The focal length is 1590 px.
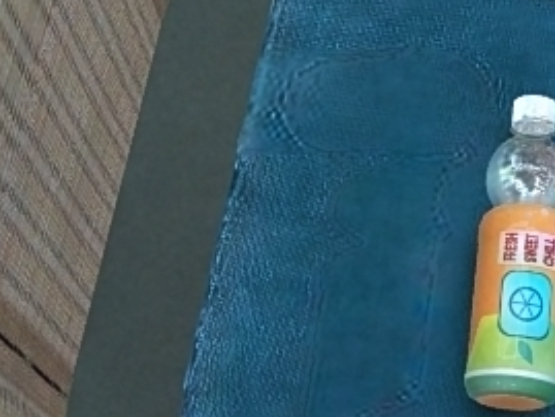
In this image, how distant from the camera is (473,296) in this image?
3.401 ft

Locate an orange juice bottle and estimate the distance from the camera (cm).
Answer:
(520,298), 100.4 cm

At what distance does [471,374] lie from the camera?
100.5cm

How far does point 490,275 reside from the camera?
101.9 cm

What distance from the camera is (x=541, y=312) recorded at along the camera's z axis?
1.003 metres

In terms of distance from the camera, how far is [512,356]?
39.08 inches

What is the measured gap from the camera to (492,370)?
0.993 m

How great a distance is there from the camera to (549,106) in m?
1.063
